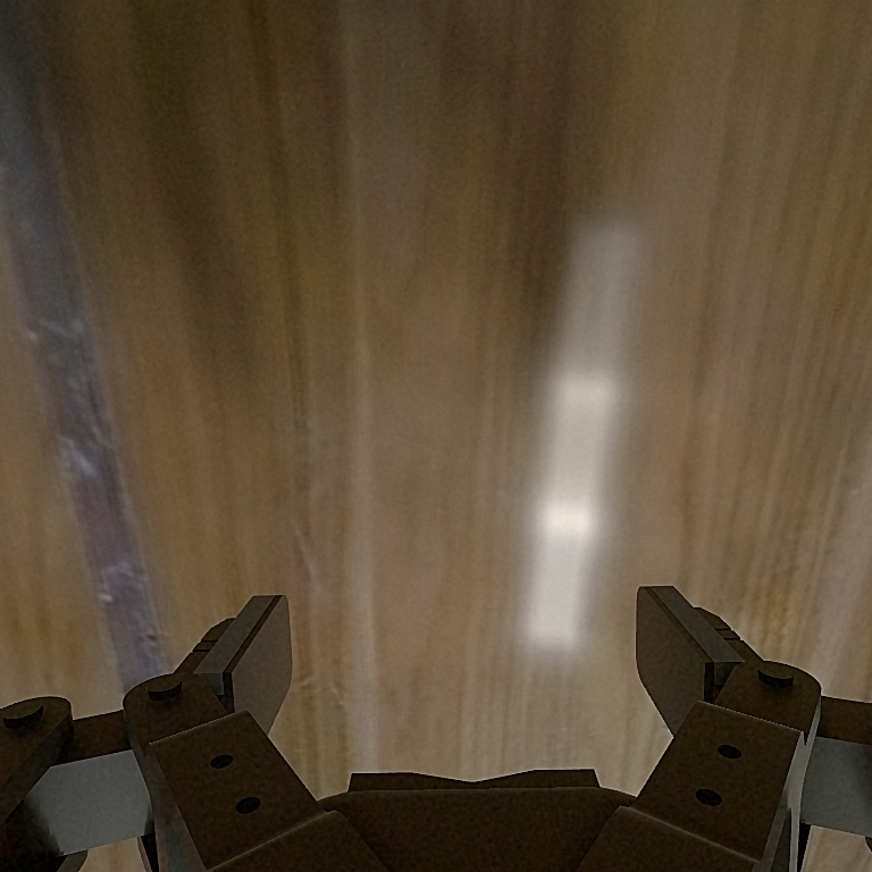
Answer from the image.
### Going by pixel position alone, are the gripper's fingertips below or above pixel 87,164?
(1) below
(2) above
1

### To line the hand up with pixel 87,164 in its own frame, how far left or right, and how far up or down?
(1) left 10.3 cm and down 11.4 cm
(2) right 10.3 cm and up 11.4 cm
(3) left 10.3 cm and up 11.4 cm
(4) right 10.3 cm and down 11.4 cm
3

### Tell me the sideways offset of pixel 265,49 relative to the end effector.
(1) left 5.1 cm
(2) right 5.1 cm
1

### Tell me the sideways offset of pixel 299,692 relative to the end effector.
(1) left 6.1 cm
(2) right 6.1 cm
1

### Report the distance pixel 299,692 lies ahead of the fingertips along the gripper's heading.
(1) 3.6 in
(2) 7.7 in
1

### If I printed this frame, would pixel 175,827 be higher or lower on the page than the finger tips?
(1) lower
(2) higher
1

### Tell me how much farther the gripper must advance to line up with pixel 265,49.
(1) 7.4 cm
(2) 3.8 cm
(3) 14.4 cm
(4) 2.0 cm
2

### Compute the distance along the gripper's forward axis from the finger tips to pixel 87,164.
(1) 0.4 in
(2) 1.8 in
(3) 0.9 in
2

